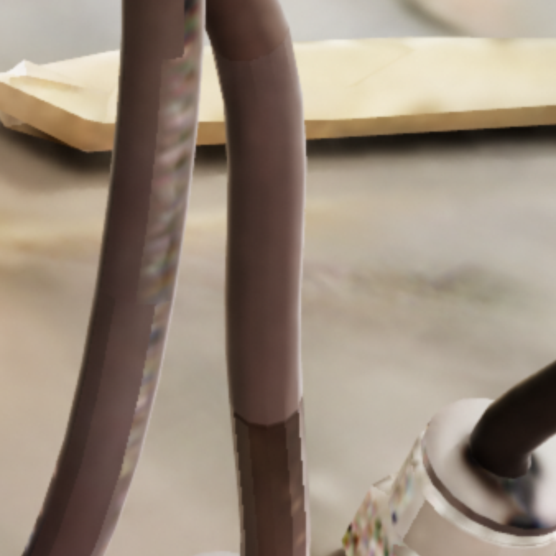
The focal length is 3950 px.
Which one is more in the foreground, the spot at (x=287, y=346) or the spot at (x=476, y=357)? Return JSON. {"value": "spot at (x=287, y=346)"}
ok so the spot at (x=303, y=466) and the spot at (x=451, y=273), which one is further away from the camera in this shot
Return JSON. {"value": "spot at (x=451, y=273)"}
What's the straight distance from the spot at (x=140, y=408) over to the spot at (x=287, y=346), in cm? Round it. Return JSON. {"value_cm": 2}
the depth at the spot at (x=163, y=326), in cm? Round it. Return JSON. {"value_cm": 31}
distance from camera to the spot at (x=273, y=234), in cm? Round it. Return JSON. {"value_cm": 32}
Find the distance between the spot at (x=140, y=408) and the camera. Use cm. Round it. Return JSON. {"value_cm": 32}
